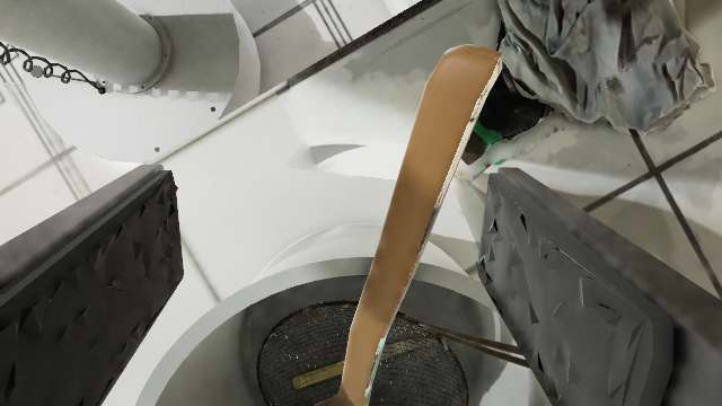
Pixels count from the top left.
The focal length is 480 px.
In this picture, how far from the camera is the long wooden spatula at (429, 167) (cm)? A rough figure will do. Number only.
22
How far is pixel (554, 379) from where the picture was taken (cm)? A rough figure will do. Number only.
6
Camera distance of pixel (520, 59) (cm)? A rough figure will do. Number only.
54
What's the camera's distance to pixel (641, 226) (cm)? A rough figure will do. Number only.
60
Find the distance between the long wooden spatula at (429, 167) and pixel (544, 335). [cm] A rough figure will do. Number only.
16
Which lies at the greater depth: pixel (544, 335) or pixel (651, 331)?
pixel (544, 335)
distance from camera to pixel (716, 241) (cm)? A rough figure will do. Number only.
60
